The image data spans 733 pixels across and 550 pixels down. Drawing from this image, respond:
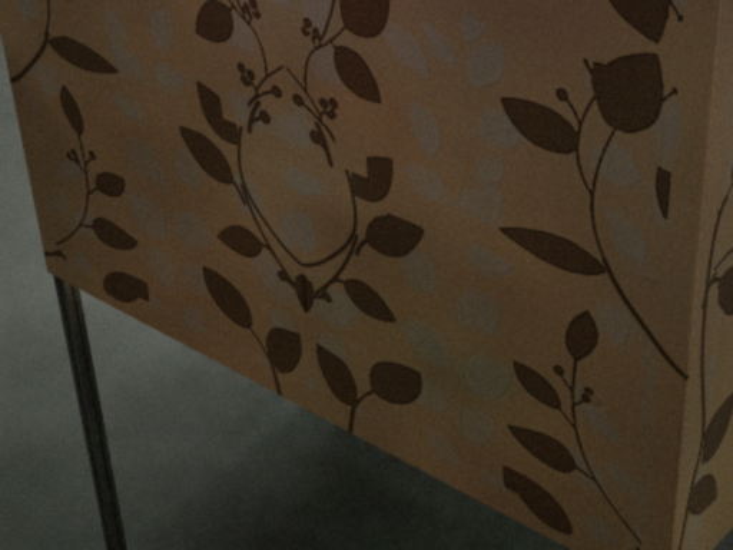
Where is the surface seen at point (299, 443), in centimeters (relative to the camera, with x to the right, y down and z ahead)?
(-14.4, 36.4, 346.6)

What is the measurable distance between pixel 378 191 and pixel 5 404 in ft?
5.752

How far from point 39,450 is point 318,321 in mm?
1333

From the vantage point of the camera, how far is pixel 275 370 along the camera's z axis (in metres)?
2.497

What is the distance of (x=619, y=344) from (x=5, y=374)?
6.852 ft

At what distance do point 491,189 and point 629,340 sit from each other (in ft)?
0.819

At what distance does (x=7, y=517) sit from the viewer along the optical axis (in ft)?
10.887

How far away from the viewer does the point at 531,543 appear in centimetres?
319.2

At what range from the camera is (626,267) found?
1.895 metres

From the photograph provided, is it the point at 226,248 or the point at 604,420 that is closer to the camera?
the point at 604,420

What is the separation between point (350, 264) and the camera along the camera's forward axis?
224.4cm

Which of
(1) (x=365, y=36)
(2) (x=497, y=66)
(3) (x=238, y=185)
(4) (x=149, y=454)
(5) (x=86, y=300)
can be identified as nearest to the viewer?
(2) (x=497, y=66)

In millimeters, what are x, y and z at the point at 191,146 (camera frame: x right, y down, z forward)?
(-258, -189, 2360)

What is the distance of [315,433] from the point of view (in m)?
3.491

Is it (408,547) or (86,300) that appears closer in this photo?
(408,547)

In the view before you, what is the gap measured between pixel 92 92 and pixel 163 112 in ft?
0.534

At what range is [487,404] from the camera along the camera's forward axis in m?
2.192

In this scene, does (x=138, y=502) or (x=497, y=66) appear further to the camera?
(x=138, y=502)

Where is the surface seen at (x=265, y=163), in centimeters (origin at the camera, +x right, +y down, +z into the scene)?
(-14.2, -15.7, 226.2)

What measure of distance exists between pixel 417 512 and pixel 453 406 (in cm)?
107.8

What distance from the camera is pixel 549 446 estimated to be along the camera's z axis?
84.56 inches

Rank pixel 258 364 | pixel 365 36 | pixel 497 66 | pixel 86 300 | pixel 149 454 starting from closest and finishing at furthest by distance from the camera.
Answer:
pixel 497 66
pixel 365 36
pixel 258 364
pixel 149 454
pixel 86 300

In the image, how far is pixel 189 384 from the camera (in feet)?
11.963
